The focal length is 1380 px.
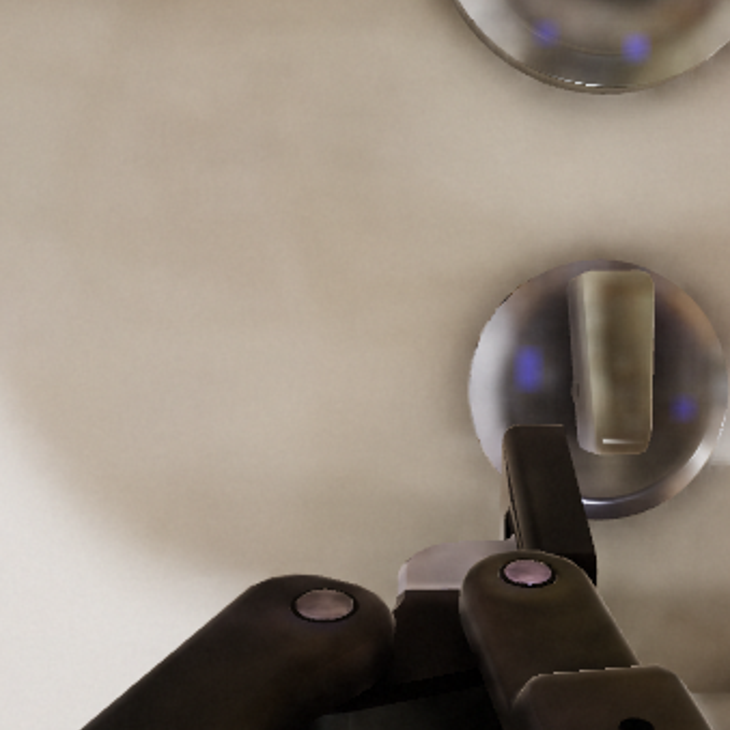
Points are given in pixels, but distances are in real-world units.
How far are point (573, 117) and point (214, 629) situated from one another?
0.120 m

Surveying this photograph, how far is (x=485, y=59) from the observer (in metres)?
0.208

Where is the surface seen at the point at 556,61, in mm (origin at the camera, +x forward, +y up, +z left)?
(202, 45, -28)

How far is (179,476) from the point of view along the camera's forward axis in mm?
207

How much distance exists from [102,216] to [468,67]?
5.9 cm

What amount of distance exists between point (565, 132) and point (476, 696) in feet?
0.367

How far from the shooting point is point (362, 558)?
0.679 feet

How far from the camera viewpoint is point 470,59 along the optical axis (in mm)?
208

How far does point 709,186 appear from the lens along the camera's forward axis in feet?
0.682

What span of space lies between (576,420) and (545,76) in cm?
5.1

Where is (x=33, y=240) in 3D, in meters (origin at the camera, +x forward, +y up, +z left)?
(0.207, 0.018, 0.049)

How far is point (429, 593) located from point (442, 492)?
0.077 metres

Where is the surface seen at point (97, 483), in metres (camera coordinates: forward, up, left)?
(0.207, -0.018, 0.039)

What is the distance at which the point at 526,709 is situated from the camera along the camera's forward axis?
0.099 metres

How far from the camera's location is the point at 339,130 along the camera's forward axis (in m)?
0.207

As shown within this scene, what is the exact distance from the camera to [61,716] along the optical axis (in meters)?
0.206

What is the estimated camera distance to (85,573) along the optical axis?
8.13 inches
